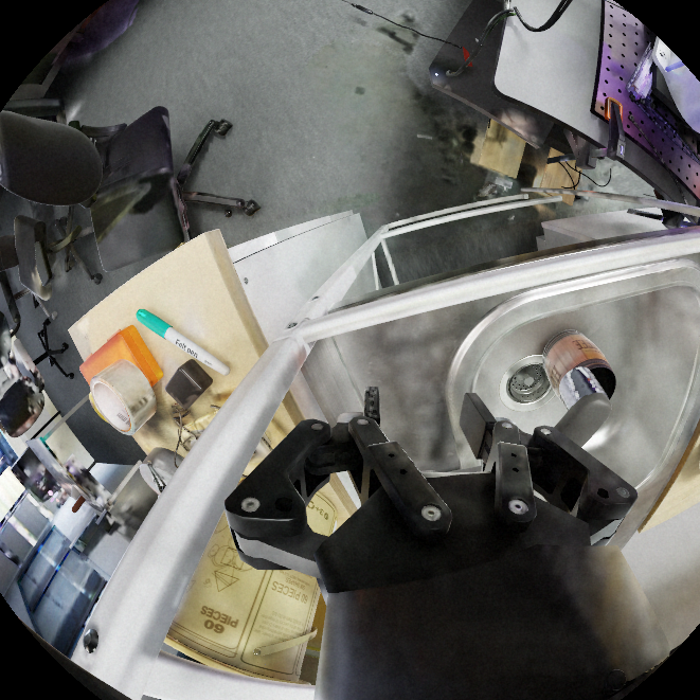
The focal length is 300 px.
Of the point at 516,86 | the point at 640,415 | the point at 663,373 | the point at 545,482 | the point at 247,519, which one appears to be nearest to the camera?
the point at 247,519

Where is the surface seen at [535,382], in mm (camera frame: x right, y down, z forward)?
(331, 59, 462)

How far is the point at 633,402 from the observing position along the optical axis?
1.233ft

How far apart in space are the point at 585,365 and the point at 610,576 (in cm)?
37.2

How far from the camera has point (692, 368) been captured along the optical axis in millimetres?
210

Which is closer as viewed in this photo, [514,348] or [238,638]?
[238,638]

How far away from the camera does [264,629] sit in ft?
0.720

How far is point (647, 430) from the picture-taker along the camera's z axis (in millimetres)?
333

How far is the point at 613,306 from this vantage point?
1.099 ft

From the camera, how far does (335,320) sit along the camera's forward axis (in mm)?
210

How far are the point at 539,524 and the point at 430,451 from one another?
0.291 meters

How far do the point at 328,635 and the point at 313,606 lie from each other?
384 mm

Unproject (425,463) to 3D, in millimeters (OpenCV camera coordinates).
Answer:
(95, 144, 354)

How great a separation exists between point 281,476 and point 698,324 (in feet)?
1.570

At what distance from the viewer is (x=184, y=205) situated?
0.782m

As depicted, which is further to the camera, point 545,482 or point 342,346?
point 342,346

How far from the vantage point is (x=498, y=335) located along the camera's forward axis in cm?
25.0

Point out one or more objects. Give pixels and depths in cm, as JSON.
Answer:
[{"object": "chair", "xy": [132, 175], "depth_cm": 65.8}, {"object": "orange box", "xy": [131, 340], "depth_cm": 31.5}, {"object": "tape roll", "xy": [132, 400], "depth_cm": 29.5}, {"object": "faucet", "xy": [580, 416], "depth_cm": 11.9}]
